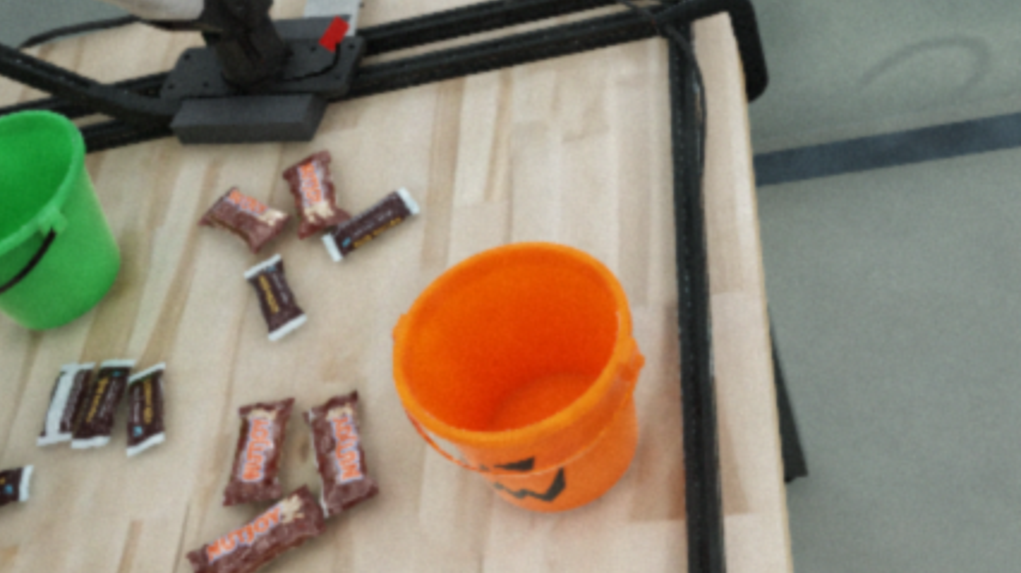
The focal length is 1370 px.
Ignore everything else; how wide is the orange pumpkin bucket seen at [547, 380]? 0.143 metres
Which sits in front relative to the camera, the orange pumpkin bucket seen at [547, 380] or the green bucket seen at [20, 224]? the orange pumpkin bucket
